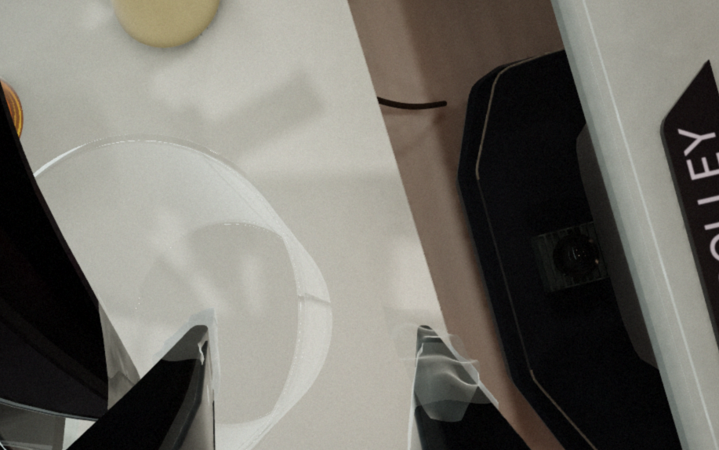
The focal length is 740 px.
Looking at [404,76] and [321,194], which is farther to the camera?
[404,76]

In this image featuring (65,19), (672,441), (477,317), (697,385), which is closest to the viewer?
(697,385)

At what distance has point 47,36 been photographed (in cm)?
34.4

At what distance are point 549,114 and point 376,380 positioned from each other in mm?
689

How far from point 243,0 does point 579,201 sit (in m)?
0.67

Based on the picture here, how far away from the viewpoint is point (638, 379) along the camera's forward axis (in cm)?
89.7

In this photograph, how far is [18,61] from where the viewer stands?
344mm

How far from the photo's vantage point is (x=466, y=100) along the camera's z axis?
1.08 metres

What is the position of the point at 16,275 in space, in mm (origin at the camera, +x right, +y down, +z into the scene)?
(-52, 8, 111)

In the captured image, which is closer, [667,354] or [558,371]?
[667,354]

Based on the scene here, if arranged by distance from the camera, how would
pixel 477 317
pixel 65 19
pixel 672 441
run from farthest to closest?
pixel 477 317 → pixel 672 441 → pixel 65 19

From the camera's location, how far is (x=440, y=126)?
107.8 centimetres

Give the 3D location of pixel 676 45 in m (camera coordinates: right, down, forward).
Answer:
(0.137, -0.077, 0.321)

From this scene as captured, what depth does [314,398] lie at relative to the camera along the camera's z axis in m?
0.32

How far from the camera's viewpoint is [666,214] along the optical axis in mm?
319

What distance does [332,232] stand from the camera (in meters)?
0.33

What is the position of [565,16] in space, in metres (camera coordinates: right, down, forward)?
(0.094, -0.096, 0.340)

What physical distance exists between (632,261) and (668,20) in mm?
106

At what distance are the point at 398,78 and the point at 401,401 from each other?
826 millimetres

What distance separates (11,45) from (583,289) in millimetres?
736

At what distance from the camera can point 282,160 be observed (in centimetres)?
33.0

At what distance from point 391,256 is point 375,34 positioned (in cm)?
83.0
